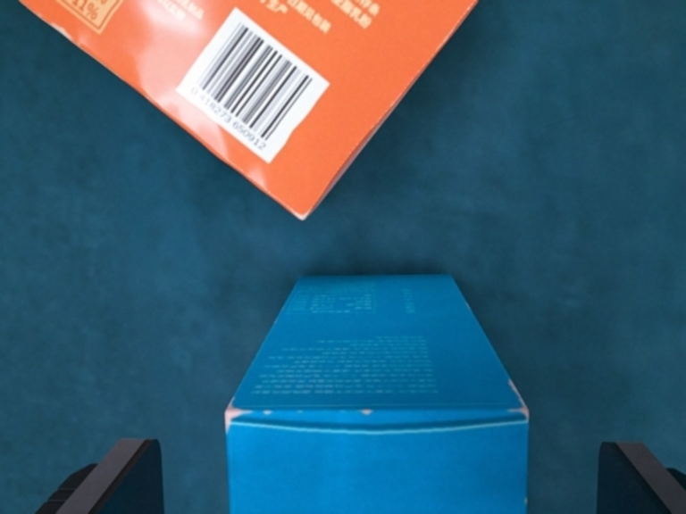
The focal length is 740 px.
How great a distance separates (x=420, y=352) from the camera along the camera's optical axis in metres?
0.168

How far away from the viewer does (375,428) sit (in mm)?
132

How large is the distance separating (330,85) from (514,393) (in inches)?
4.17

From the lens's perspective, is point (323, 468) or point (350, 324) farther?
point (350, 324)

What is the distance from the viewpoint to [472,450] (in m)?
0.132

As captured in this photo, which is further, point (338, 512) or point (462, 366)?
point (462, 366)

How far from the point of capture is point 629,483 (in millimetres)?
125

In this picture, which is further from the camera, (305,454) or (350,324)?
(350,324)

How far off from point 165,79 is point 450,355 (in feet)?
0.367

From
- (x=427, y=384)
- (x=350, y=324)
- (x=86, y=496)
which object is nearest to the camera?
(x=86, y=496)

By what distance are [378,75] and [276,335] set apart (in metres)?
0.078

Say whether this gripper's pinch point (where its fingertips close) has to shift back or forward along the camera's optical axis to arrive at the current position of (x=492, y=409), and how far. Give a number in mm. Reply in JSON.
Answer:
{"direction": "back", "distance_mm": 19}

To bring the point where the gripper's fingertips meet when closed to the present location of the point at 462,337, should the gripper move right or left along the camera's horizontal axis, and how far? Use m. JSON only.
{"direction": "right", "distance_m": 0.022}

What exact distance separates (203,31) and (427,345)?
10.7cm

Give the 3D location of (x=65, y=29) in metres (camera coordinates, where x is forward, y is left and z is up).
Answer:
(0.207, 0.078, 0.064)

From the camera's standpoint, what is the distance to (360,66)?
20.5cm

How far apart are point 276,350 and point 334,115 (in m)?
0.072

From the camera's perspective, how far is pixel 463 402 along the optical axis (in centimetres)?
13.5

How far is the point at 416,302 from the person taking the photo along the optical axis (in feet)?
0.716

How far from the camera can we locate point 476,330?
185 millimetres

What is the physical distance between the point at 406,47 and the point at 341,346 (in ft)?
0.283

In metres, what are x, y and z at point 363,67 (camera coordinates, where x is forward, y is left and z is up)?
(0.205, -0.006, 0.053)

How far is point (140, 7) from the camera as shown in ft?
0.671

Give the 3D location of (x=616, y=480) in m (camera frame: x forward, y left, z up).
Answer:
(0.132, -0.049, -0.040)

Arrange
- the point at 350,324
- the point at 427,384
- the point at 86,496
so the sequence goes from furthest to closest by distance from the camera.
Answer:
1. the point at 350,324
2. the point at 427,384
3. the point at 86,496

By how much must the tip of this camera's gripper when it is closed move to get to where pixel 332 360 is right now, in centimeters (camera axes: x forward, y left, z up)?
(1.2, 0.9, 2.1)

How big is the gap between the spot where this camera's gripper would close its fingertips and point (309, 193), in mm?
88
